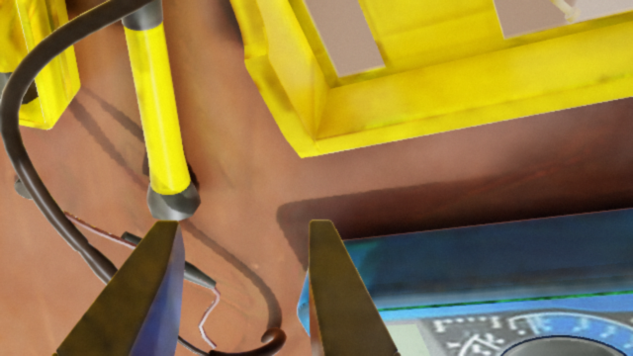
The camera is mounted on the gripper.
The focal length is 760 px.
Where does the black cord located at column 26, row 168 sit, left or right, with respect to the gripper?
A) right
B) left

B)

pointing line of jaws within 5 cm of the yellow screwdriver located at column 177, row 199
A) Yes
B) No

A)

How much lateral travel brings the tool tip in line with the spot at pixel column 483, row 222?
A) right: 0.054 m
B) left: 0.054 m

A)

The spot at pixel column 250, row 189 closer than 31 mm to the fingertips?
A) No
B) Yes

A)

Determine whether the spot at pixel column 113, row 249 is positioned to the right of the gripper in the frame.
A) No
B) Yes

A)

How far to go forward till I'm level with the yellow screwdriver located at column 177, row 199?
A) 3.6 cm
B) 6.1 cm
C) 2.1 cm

A)

